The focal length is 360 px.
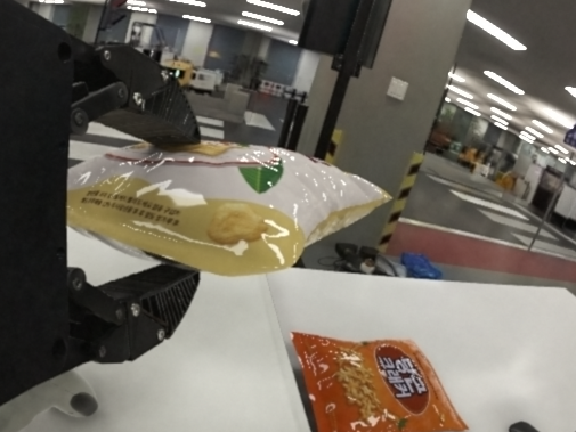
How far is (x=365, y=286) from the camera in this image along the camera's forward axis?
656 millimetres

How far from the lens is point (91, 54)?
3.96 inches

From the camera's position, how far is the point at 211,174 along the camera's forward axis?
0.472 ft

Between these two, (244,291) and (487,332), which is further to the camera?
(487,332)

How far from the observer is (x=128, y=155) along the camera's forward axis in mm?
169

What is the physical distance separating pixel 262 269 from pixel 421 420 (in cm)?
36.1

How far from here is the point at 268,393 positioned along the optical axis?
1.049 feet

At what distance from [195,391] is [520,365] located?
1.864 feet

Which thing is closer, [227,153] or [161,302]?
[161,302]

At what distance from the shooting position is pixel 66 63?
0.069 meters

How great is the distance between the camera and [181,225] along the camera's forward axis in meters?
0.122

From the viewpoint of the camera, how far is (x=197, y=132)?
0.607 ft

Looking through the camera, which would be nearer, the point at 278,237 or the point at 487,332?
the point at 278,237

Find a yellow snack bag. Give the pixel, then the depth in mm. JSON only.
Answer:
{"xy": [221, 211], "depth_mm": 124}

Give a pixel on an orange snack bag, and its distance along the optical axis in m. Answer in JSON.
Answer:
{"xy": [370, 377], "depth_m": 0.362}

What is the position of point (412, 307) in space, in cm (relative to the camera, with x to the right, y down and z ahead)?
(23.3, 17.1, 62.7)

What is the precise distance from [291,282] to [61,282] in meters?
0.546

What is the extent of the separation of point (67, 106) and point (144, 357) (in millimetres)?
309

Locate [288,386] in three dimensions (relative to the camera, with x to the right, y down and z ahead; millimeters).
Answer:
(-1, 173, 334)
